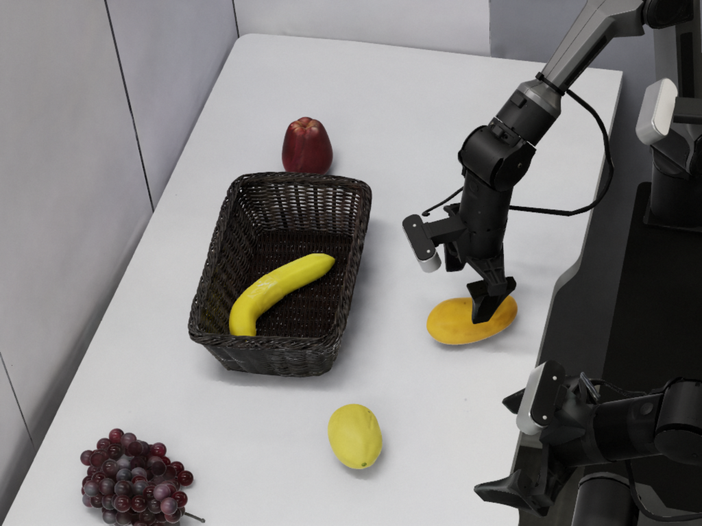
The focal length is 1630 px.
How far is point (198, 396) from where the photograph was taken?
201.6 centimetres

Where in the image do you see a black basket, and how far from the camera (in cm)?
(320,355), 197.2 cm

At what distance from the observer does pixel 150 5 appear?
7.036 feet

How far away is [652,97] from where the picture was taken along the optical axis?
1655 mm

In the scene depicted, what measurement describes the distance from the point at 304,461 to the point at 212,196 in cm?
48.1

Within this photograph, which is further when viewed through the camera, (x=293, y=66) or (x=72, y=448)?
(x=293, y=66)

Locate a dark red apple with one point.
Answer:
(300, 139)

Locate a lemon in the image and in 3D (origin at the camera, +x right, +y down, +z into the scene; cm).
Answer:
(344,437), at (-0.8, 20.3, 188.7)

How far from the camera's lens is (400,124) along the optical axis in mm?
2332

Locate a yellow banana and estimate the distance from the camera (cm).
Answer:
[240,313], 203.5 cm

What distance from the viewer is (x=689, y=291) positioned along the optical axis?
204.9cm

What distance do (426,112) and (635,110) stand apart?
324 millimetres

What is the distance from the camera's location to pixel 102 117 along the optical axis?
2046 mm

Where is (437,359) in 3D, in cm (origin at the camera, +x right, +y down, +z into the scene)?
(10.8, 12.0, 202.8)

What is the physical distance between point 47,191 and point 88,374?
0.842 ft

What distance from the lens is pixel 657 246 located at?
2.106m

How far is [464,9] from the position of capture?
7.762 ft

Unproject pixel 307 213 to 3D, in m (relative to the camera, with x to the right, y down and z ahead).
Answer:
(-0.058, -0.066, 2.160)

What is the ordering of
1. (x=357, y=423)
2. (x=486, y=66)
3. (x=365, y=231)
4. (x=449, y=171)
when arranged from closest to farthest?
(x=357, y=423) < (x=365, y=231) < (x=449, y=171) < (x=486, y=66)

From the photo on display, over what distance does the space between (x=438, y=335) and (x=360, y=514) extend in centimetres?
26.1

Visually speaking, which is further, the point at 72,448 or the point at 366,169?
the point at 366,169
